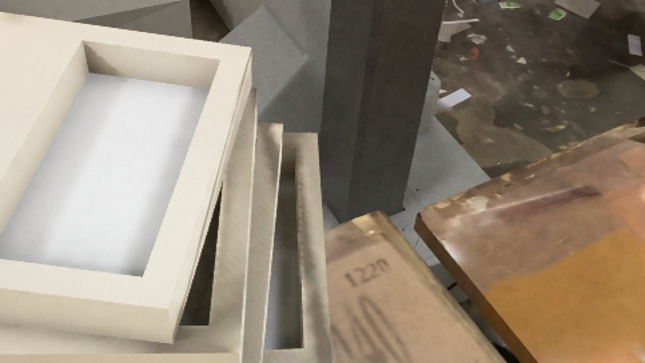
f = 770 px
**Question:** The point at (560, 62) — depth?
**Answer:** 2.10 meters

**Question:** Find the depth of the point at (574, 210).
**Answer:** 0.58 meters

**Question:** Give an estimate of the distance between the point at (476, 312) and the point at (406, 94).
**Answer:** 0.59 meters

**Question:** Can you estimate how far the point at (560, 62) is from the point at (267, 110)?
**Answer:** 1.14 meters

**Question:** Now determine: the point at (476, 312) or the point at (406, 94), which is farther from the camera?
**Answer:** the point at (476, 312)

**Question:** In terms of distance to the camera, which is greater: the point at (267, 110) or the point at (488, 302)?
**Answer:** the point at (267, 110)

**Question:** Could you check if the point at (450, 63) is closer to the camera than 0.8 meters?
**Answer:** no

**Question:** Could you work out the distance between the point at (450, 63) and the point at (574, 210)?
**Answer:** 1.53 meters

